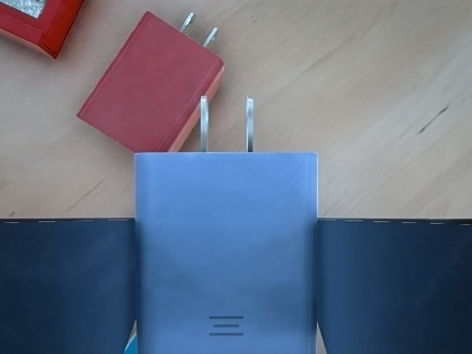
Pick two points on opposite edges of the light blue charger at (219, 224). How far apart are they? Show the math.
Real size ≈ 4.3 cm
Opposite edges: (135, 224), (316, 224)
Size in the image = 316 − 135 = 181 px
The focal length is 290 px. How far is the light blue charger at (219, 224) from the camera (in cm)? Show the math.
Distance from the camera = focal length × real size / size in the image = 290 × 4.3 / 181 = 6.9 cm
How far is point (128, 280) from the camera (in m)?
0.067
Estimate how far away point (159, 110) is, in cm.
12.0
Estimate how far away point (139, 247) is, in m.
0.068
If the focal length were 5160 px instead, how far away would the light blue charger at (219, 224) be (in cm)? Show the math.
Distance from the camera = focal length × real size / size in the image = 5160 × 4.3 / 181 = 122.6 cm
